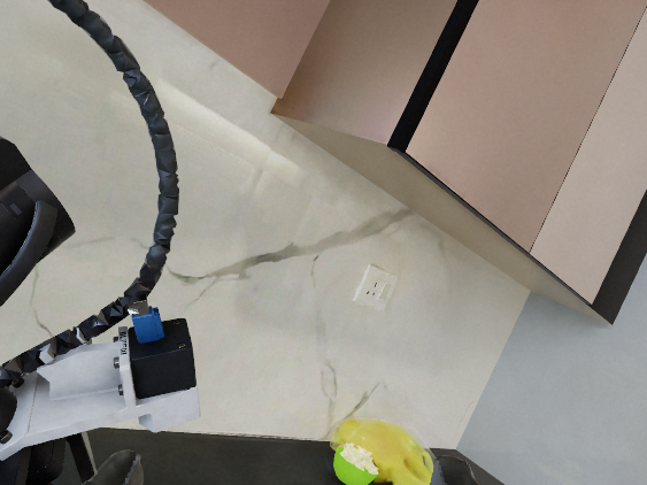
gap fingertips the spot at pixel x=177, y=362 - 18.6 centimetres
the spot at pixel x=67, y=377 fingertip range - 20.7 centimetres
the spot at pixel x=110, y=308 offset from fingertips along pointing direction - 15.1 centimetres
